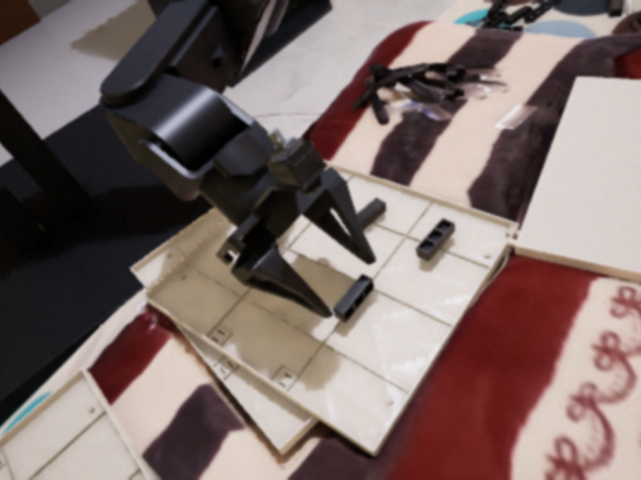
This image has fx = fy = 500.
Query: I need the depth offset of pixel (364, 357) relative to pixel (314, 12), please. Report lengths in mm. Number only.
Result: -1354
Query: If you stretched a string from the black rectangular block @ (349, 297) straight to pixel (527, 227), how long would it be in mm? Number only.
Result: 172
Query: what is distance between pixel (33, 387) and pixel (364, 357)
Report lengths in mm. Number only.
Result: 516
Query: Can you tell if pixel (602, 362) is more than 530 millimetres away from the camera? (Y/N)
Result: N.
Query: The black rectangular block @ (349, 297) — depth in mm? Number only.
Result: 429
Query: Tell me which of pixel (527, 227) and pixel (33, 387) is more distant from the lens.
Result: pixel (33, 387)
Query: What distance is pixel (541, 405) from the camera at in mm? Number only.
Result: 350
